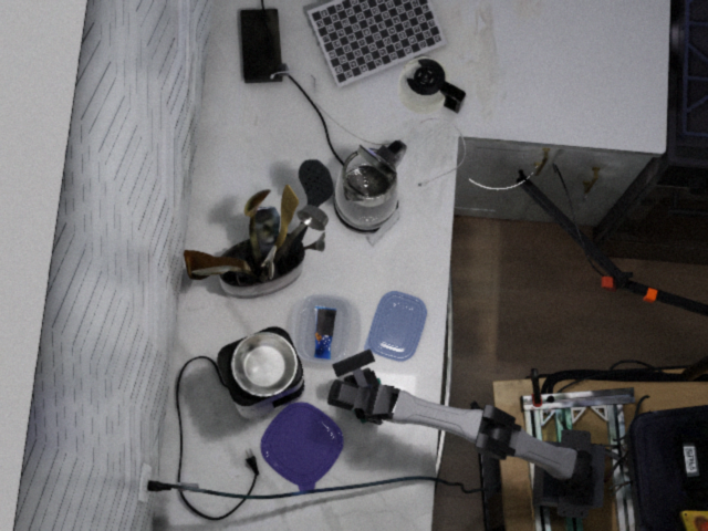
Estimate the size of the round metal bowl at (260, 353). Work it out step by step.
True size ≈ 14.0 cm
Edges: (231, 363), (297, 363)
Size in the image = 297 - 231 = 66 px
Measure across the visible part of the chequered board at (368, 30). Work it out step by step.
True size ≈ 29.7 cm
Edges: (321, 49), (432, 5)
Size in the image = √((432 - 321)² + (49 - 5)²) = 119 px
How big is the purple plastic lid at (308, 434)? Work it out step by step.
True size ≈ 17.3 cm
Edges: (277, 472), (326, 414)
Size in the image = √((326 - 277)² + (472 - 414)²) = 76 px
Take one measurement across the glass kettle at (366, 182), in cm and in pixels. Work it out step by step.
True size ≈ 14.3 cm
Edges: (337, 177), (399, 188)
Size in the image = √((399 - 337)² + (188 - 177)²) = 63 px
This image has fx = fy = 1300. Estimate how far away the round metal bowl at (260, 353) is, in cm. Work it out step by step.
Depth = focal length · true size / size in the image = 1300 · 14.0 / 66 = 275.8 cm
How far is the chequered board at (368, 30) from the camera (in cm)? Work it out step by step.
Depth = focal length · true size / size in the image = 1300 · 29.7 / 119 = 324.5 cm
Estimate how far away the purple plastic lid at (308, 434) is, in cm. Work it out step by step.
Depth = focal length · true size / size in the image = 1300 · 17.3 / 76 = 295.9 cm
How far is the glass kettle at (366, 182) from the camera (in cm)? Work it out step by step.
Depth = focal length · true size / size in the image = 1300 · 14.3 / 63 = 295.1 cm
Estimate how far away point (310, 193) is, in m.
2.881
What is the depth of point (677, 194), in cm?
332.3
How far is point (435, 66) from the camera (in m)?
3.112
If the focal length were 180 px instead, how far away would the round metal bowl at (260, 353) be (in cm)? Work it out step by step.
Depth = focal length · true size / size in the image = 180 · 14.0 / 66 = 38.2 cm
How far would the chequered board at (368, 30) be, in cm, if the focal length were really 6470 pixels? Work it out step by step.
Depth = focal length · true size / size in the image = 6470 · 29.7 / 119 = 1614.8 cm
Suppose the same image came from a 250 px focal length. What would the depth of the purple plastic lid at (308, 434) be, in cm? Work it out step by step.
Depth = focal length · true size / size in the image = 250 · 17.3 / 76 = 56.9 cm
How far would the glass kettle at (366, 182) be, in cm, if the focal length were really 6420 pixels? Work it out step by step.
Depth = focal length · true size / size in the image = 6420 · 14.3 / 63 = 1457.2 cm
